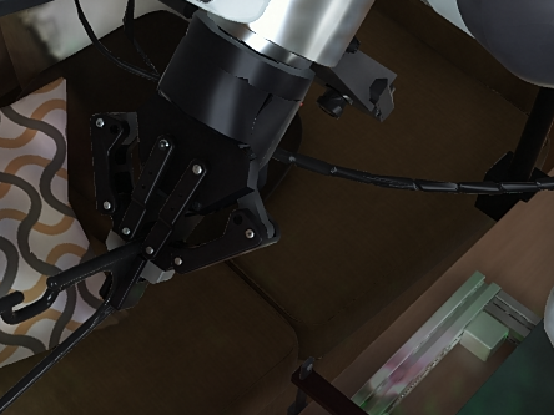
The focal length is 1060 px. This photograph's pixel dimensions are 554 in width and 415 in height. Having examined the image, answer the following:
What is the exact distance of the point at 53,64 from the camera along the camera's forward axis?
170.7 cm

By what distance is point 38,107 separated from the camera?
4.889 feet

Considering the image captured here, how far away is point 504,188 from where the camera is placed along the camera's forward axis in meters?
0.81

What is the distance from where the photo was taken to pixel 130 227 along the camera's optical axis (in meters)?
0.60

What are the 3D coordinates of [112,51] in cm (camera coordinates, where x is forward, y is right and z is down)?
(173.3, -27.1, -25.7)

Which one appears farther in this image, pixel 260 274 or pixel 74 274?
pixel 260 274

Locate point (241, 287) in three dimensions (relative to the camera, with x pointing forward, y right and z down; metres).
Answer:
(1.651, -0.056, 0.125)

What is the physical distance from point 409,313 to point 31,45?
2.510 feet

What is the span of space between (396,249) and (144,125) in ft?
3.83

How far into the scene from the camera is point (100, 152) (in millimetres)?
602

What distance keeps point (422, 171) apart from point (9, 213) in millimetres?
729

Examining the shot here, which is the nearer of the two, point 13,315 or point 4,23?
point 13,315

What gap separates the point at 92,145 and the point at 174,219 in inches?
2.70

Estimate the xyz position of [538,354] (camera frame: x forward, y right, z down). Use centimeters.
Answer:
(124.9, 30.5, 17.2)

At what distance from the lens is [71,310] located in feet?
4.87

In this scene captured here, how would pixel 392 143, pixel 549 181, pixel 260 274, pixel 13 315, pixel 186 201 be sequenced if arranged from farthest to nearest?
pixel 392 143, pixel 260 274, pixel 549 181, pixel 186 201, pixel 13 315

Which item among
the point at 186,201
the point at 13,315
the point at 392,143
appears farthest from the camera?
the point at 392,143

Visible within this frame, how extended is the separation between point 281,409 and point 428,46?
0.74 meters

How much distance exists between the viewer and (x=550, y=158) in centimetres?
246.9

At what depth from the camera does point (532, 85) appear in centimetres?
194.0

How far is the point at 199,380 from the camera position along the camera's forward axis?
1.54 metres

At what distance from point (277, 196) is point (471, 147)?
0.36 metres

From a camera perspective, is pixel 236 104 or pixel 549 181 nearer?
pixel 236 104
